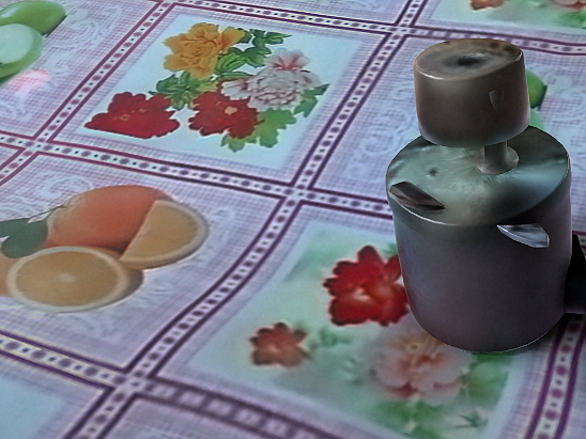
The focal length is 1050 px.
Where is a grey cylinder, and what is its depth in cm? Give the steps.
Location: (475, 266)
Edge pixels: (449, 40), (512, 350)
Span in the image = sqrt((512 - 449)**2 + (350 - 40)**2) = 316 px
Real span ~ 10.4 cm
Depth = focal length * real span / span in the image = 1050 * 10.4 / 316 = 34.6 cm
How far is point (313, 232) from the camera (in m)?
0.406
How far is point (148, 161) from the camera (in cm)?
44.5
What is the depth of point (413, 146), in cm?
35.4
